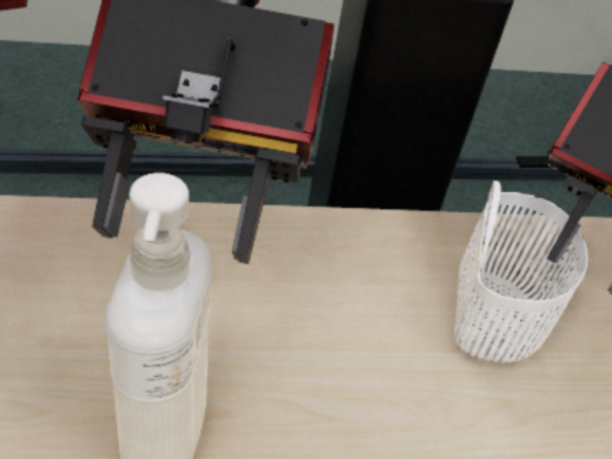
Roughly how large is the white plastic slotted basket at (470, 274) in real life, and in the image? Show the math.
True size ≈ 16.0 cm
Opposite edges: (486, 359), (549, 202)
Size in pixels = √((549 − 486)² + (359 − 202)²) = 169 px
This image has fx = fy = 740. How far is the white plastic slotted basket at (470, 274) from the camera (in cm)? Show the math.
Distance = focal length × true size / size in pixels = 740 × 16.0 / 169 = 70.1 cm
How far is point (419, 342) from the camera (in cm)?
67.0
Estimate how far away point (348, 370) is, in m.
0.64
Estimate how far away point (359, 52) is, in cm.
85.5
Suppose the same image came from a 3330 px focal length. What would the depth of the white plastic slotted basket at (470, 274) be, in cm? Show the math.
Distance = focal length × true size / size in pixels = 3330 × 16.0 / 169 = 315.3 cm
